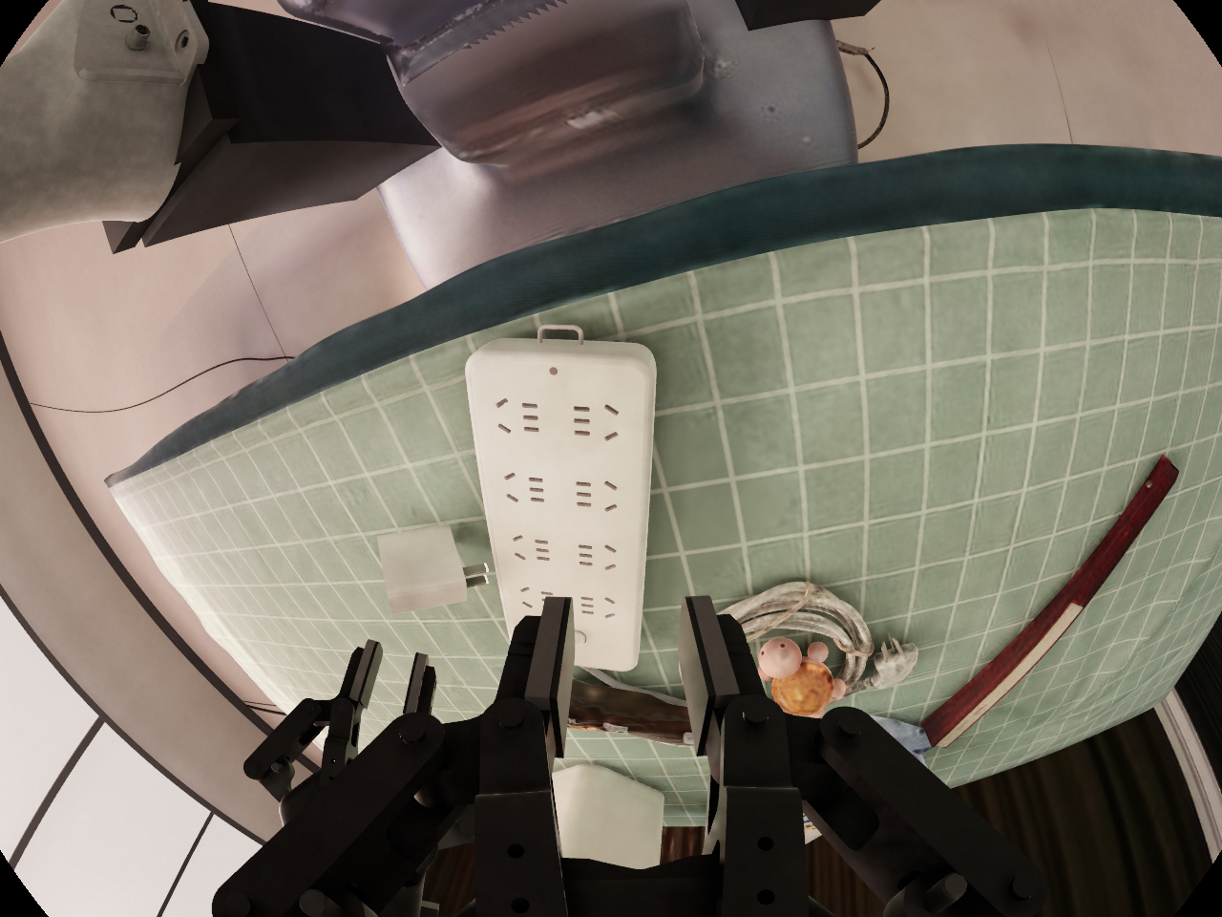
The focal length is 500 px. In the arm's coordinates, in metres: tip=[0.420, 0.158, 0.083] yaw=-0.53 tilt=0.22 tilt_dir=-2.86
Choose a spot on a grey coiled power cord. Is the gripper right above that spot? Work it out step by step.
Grey coiled power cord: pixel (803, 592)
Where the gripper would land: (664, 397)
Offset right in the picture ≈ 0.099 m
Offset up in the picture ≈ -0.123 m
Picture right, in the arm's axes = (cos(yaw), sin(yaw)) = (cos(-0.53), sin(-0.53)) = (0.863, -0.506)
Picture up, in the arm's axes = (-sin(yaw), cos(yaw)) = (0.506, 0.863)
Move = offset right * picture right + offset up * picture up = 0.099 * (0.863, -0.506) + (-0.123) * (0.506, 0.863) = (0.023, -0.156) m
Target = tip + move = (0.420, 0.158) + (0.023, -0.156) = (0.443, 0.002) m
Length of the move = sqrt(0.023^2 + (-0.156)^2) = 0.158 m
Lined up (within 0.02 m)? 0.158 >= 0.02, so no
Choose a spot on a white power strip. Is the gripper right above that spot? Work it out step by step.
White power strip: pixel (579, 448)
Where the gripper would land: (664, 397)
Offset right in the picture ≈ -0.039 m
Offset up in the picture ≈ -0.017 m
Picture right, in the arm's axes = (cos(yaw), sin(yaw)) = (cos(-0.53), sin(-0.53)) = (0.863, -0.506)
Picture up, in the arm's axes = (-sin(yaw), cos(yaw)) = (0.506, 0.863)
Move = offset right * picture right + offset up * picture up = -0.039 * (0.863, -0.506) + (-0.017) * (0.506, 0.863) = (-0.042, 0.005) m
Target = tip + move = (0.420, 0.158) + (-0.042, 0.005) = (0.378, 0.163) m
Length of the move = sqrt((-0.042)^2 + 0.005^2) = 0.042 m
Lined up (within 0.02 m)? 0.042 >= 0.02, so no
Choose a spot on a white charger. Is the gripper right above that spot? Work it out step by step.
White charger: pixel (431, 565)
Where the gripper would land: (664, 397)
Offset right in the picture ≈ -0.133 m
Offset up in the picture ≈ -0.100 m
Picture right, in the arm's axes = (cos(yaw), sin(yaw)) = (cos(-0.53), sin(-0.53)) = (0.863, -0.506)
Picture up, in the arm's axes = (-sin(yaw), cos(yaw)) = (0.506, 0.863)
Move = offset right * picture right + offset up * picture up = -0.133 * (0.863, -0.506) + (-0.100) * (0.506, 0.863) = (-0.165, -0.019) m
Target = tip + move = (0.420, 0.158) + (-0.165, -0.019) = (0.255, 0.139) m
Length of the move = sqrt((-0.165)^2 + (-0.019)^2) = 0.166 m
Lined up (within 0.02 m)? 0.166 >= 0.02, so no
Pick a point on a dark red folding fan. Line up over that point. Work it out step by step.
Dark red folding fan: pixel (1016, 659)
Where the gripper would land: (664, 397)
Offset right in the picture ≈ 0.318 m
Offset up in the picture ≈ -0.194 m
Picture right, in the arm's axes = (cos(yaw), sin(yaw)) = (cos(-0.53), sin(-0.53)) = (0.863, -0.506)
Picture up, in the arm's axes = (-sin(yaw), cos(yaw)) = (0.506, 0.863)
Move = offset right * picture right + offset up * picture up = 0.318 * (0.863, -0.506) + (-0.194) * (0.506, 0.863) = (0.176, -0.328) m
Target = tip + move = (0.420, 0.158) + (0.176, -0.328) = (0.596, -0.170) m
Length of the move = sqrt(0.176^2 + (-0.328)^2) = 0.372 m
Lined up before moving (within 0.02 m)? 0.372 >= 0.02, so no
